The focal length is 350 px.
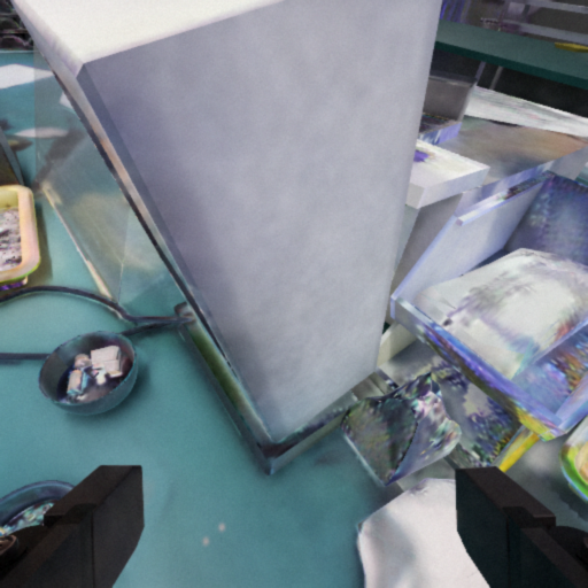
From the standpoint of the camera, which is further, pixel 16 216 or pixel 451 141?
pixel 16 216

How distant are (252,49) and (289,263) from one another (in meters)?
0.061

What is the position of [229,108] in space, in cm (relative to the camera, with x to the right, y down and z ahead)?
(-1.3, -3.8, 7.2)

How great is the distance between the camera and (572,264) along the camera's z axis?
25.7 centimetres

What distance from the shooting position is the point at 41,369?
0.237 metres

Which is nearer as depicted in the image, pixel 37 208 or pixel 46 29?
pixel 46 29

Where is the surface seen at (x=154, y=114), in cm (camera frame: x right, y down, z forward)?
(-2.6, -3.3, 6.4)

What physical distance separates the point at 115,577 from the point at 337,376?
155mm

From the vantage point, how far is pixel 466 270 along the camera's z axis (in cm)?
30.2

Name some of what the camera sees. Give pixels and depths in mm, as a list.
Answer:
- yellow parts tray (31, 254): 326 mm
- small round bowl (107, 356): 262 mm

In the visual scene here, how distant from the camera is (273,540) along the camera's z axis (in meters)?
0.207

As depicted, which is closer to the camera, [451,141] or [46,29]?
[46,29]

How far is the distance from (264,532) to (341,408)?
89 millimetres

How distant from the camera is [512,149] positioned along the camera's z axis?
1.015 ft

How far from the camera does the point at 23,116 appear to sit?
24.75 inches

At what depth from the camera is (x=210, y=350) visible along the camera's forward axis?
0.873 feet

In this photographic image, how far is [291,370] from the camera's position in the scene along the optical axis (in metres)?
0.166

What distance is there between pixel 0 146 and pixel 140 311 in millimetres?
272
